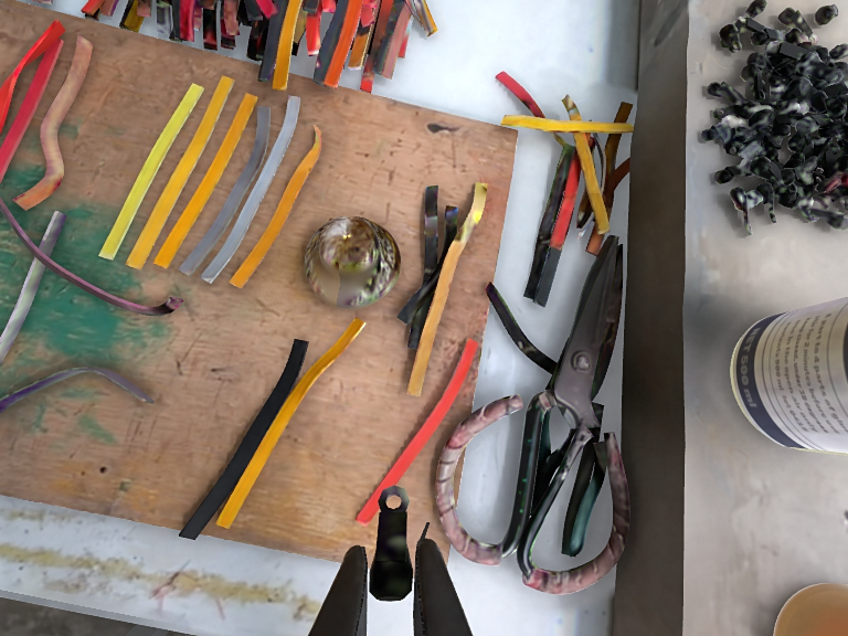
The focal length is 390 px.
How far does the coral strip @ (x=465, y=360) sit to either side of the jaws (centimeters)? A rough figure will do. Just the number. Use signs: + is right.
4

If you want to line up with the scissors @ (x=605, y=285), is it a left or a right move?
right

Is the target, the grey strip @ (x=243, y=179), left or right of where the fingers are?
left

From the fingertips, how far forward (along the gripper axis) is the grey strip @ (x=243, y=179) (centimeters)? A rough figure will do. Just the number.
23

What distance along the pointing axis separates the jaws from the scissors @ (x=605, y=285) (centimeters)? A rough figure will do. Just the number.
20

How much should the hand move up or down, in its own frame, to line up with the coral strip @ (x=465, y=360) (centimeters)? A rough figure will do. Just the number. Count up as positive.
-4

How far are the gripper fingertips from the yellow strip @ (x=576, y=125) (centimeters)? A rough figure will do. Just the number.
31

